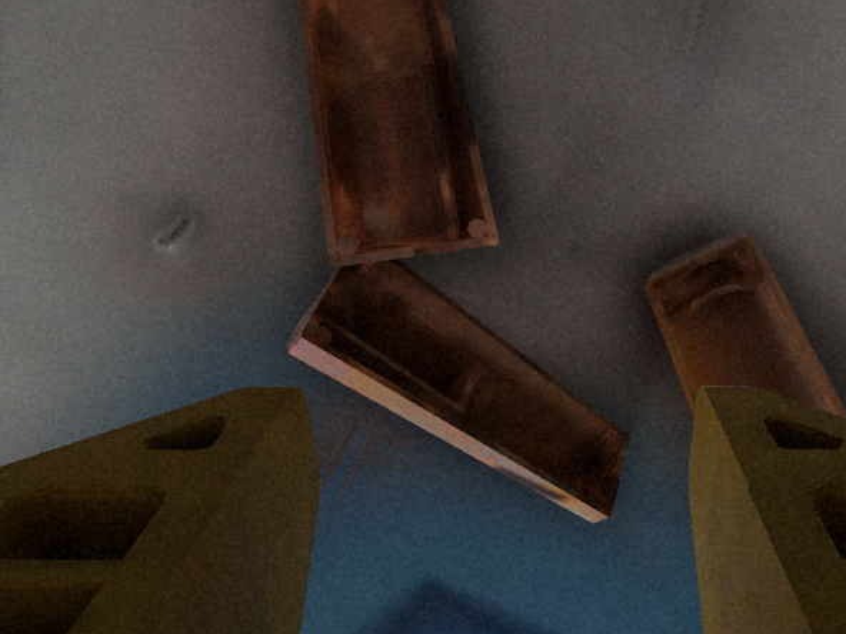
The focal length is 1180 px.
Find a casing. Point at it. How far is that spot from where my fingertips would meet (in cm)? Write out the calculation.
Where the fingertips would meet: pixel (502, 431), depth ≈ 10.9 cm
Casing: pixel (573, 453), depth ≈ 16.8 cm
Forward = object depth - fingertip depth = 16.8 - 10.9 = 5.9 cm
Right of the fingertips ≈ 0.8 cm
Down from the fingertips ≈ 0.8 cm
Distance = sqrt(forward^2 + right^2 + down^2) = sqrt(5.9^2 + 0.8^2 + 0.8^2) = 6.0 cm
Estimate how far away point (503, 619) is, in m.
0.178
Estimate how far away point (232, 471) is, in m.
0.087
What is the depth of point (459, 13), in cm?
15.2
